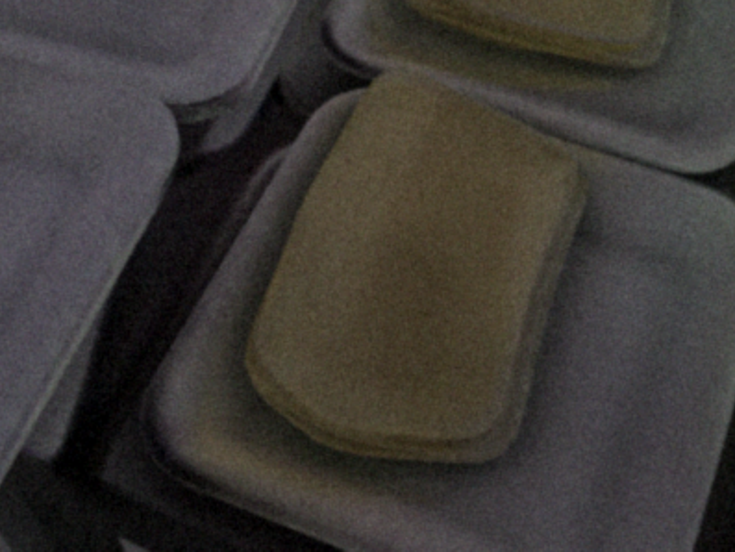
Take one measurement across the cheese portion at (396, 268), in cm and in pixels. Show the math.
True size ≈ 7.5 cm
Endpoints: (292, 225), (544, 329)
Size in pixels = √((544 - 292)² + (329 - 225)²) = 273 px
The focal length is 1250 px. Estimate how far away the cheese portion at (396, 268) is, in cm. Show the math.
Distance from the camera = focal length · true size / size in pixels = 1250 · 7.5 / 273 = 34.3 cm
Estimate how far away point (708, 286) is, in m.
0.36
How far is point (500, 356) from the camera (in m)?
0.33
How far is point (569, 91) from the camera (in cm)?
40.7
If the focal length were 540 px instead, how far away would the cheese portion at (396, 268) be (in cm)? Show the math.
Distance from the camera = focal length · true size / size in pixels = 540 · 7.5 / 273 = 14.8 cm
